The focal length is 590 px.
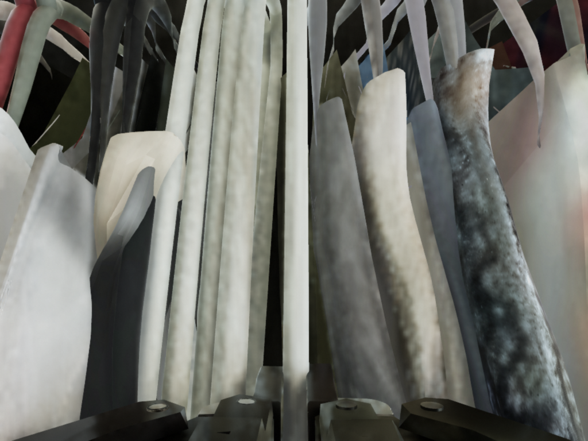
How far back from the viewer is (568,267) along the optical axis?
0.210 meters

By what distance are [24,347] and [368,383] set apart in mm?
99

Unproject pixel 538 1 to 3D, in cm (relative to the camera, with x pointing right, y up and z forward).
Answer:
(23.2, 20.7, 56.2)

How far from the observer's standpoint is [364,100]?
21.2 centimetres

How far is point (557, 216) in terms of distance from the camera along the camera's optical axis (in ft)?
0.749

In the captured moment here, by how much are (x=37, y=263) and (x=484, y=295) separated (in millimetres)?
116

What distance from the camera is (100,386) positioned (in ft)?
0.510

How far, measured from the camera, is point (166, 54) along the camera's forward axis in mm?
512

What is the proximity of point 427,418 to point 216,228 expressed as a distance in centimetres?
9.9

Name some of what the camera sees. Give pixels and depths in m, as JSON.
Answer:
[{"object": "slate blue shirt", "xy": [426, 122], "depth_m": 0.212}, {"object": "navy patterned shirt", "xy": [496, 301], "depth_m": 0.161}, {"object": "empty white hanger", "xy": [294, 245], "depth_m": 0.176}]

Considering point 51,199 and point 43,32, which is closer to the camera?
point 51,199

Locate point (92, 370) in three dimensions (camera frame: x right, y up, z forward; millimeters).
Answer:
(-53, -39, 156)

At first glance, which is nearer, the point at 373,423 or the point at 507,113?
the point at 373,423

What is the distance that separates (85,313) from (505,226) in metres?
0.118

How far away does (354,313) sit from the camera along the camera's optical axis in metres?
0.185

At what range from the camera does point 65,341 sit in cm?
14.2

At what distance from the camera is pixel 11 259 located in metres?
0.134

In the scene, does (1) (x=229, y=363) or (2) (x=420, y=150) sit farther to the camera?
(2) (x=420, y=150)
